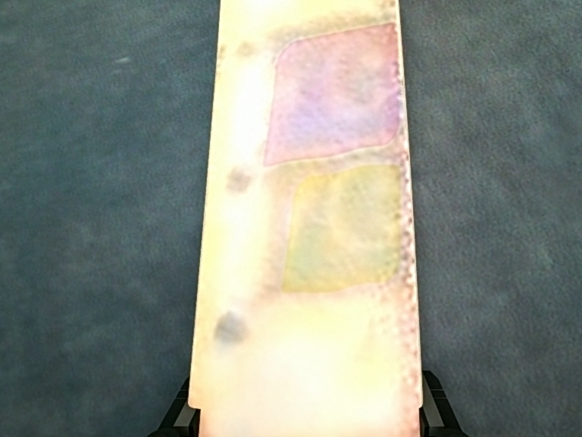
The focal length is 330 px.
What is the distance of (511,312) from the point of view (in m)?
0.150

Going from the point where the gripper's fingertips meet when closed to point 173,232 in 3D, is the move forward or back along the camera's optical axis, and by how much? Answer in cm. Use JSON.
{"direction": "forward", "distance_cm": 2.8}

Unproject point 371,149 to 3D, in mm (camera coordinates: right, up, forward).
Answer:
(34, 29, 133)

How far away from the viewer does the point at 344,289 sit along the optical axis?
0.123 m

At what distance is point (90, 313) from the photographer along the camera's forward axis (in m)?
0.175

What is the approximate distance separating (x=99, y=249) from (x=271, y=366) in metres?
0.115

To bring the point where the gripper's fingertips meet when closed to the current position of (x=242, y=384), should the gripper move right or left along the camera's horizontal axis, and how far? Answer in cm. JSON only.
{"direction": "left", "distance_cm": 2.8}

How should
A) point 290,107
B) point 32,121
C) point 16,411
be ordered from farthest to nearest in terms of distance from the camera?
1. point 32,121
2. point 16,411
3. point 290,107

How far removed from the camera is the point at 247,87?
0.144 m

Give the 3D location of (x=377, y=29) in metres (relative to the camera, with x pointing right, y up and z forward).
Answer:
(0.039, 0.084, 0.143)

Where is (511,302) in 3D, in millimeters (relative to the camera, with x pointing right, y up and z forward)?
(110, -42, 151)

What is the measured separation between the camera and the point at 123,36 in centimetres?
20.5

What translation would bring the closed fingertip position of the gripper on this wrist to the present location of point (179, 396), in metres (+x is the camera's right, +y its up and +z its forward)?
(-0.053, 0.001, -0.018)

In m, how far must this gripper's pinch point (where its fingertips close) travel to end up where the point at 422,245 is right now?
0.080

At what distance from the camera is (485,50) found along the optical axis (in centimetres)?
17.9

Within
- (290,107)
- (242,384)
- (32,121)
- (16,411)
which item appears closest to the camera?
(242,384)

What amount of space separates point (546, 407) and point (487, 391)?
0.028 m

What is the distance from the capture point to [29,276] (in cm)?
18.2

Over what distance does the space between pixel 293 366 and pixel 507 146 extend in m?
0.157

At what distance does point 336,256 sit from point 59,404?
152 mm

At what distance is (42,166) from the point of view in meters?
0.194

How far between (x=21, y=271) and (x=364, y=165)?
0.180 meters

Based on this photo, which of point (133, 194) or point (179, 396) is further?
point (133, 194)

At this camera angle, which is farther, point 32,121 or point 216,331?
point 32,121

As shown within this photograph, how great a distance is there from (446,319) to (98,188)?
7.59 inches

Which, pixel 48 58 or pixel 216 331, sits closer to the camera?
pixel 216 331

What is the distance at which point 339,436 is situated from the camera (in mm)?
113
